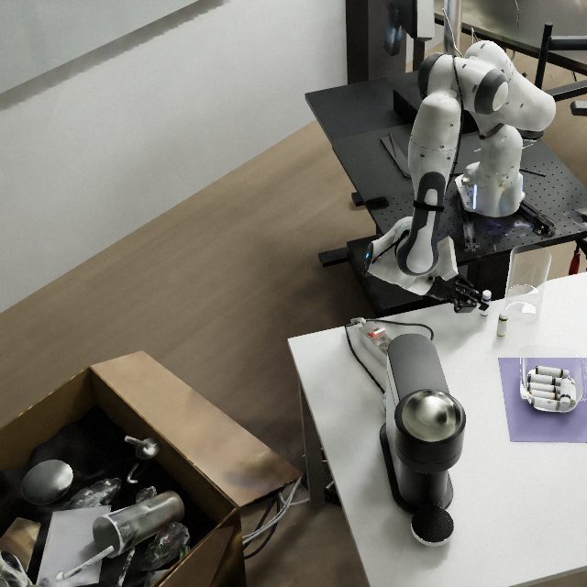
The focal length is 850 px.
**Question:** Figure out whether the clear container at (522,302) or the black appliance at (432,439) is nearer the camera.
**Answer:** black appliance

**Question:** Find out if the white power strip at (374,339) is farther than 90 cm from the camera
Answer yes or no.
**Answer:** Yes

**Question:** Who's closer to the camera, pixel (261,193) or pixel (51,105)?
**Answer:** pixel (51,105)

